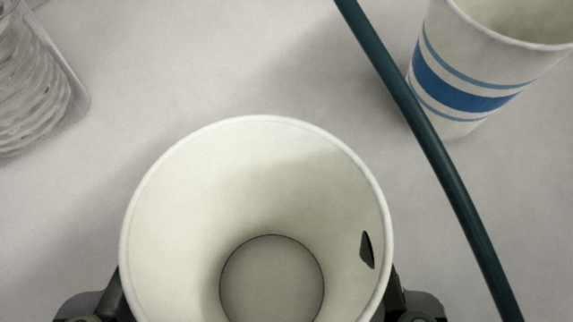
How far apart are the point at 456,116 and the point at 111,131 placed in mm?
244

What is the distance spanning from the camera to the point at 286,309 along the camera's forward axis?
213 millimetres

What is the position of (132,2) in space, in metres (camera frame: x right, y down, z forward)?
(-0.139, -0.144, 0.347)

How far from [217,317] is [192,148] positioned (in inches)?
3.72

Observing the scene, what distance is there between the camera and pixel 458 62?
0.206m

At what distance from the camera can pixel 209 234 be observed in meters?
0.192

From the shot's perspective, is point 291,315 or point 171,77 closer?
point 291,315

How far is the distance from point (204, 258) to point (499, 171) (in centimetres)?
21.2

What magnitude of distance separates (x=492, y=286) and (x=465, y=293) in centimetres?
9.2

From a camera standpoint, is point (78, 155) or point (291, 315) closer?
point (291, 315)

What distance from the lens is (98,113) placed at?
0.293 m

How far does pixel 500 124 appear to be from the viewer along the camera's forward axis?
0.949 feet

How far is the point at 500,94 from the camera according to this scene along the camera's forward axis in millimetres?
218

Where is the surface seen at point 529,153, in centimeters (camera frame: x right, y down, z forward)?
(17.7, -0.6, 27.8)

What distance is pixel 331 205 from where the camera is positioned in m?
0.169

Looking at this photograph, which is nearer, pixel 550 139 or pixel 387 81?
pixel 387 81

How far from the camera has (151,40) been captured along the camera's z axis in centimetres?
32.6
